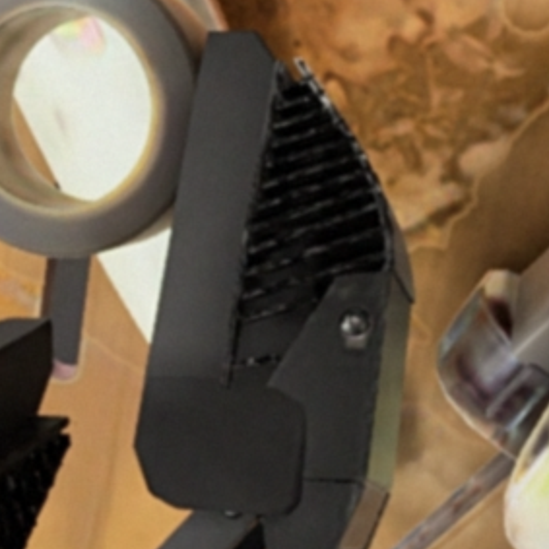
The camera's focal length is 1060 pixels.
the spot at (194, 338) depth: 173 millimetres
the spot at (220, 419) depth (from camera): 166 millimetres
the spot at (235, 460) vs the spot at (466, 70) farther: the spot at (466, 70)
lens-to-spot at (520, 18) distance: 326 millimetres
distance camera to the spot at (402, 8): 334 millimetres
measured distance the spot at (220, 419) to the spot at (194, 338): 14 millimetres
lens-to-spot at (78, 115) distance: 330 millimetres
